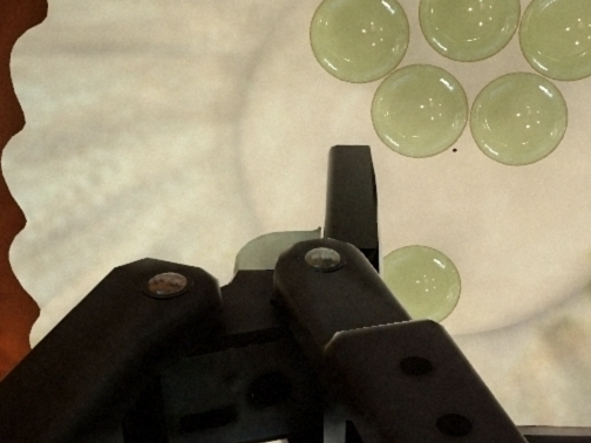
distance camera to the point at 99,5 - 163mm.
the green glass disc seen at 565,43 depth estimate - 189mm.
Euclidean distance the point at 99,5 to the green glass disc seen at 565,43 - 85mm.
depth to the point at 395,342 - 99mm.
3D distance between the point at 121,365 and the point at 529,397 - 133mm.
more remote of the point at 121,365 and the point at 529,397 - The point at 529,397.
